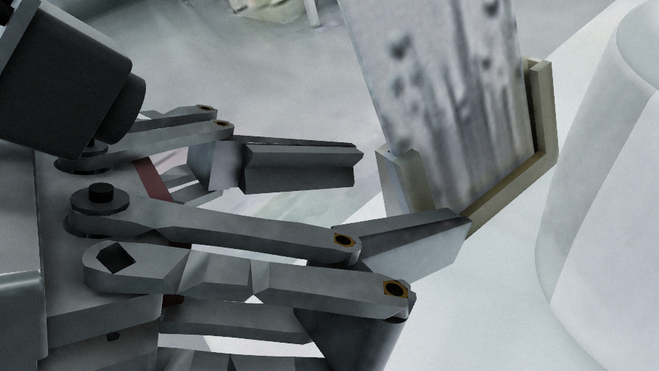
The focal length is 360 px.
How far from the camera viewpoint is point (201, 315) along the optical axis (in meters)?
0.091

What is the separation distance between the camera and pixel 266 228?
0.277 ft

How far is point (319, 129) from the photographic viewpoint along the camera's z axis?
1660 mm

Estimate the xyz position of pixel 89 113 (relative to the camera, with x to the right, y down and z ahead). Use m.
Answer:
(-0.046, -0.014, 0.069)

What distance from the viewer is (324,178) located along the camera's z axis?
0.173 m

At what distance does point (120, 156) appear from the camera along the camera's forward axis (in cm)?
10.0

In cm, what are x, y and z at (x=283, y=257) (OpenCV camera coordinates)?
(-14.9, 23.5, 117.8)

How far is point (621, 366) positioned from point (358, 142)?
142.9 centimetres

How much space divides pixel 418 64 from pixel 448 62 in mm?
16

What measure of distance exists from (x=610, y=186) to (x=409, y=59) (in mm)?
81

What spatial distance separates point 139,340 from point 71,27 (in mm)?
60

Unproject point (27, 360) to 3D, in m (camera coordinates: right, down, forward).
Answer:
(-0.045, 0.026, 0.055)

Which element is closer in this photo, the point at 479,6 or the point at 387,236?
the point at 387,236

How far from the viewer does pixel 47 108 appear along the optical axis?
0.214 ft

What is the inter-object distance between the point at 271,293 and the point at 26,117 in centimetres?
5.3

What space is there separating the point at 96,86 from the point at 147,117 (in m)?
0.063

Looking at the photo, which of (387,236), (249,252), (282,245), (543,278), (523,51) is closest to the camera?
(282,245)

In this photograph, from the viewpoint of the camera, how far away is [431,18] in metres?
0.141

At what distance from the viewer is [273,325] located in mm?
94

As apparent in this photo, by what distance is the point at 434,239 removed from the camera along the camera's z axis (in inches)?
4.66

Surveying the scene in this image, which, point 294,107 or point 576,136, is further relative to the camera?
point 294,107

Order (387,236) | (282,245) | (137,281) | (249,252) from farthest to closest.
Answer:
(249,252)
(387,236)
(282,245)
(137,281)

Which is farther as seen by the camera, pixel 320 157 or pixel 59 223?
pixel 320 157
